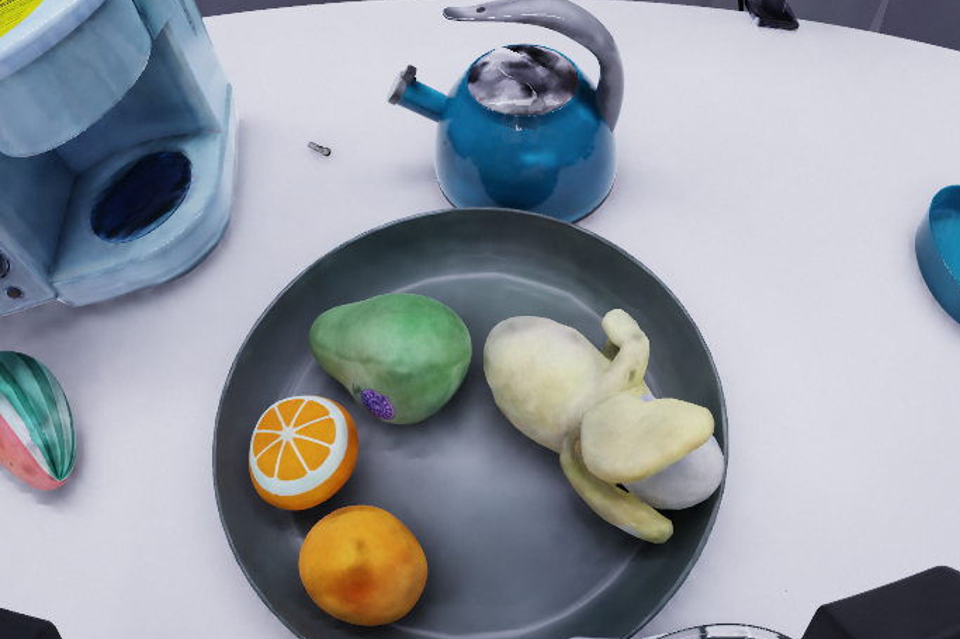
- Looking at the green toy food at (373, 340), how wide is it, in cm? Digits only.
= 6.6
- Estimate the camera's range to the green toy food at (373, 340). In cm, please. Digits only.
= 27.1
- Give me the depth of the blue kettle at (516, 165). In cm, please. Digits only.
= 33.5
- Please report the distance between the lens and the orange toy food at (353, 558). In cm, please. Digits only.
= 22.6
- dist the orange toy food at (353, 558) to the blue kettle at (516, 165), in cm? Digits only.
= 22.3
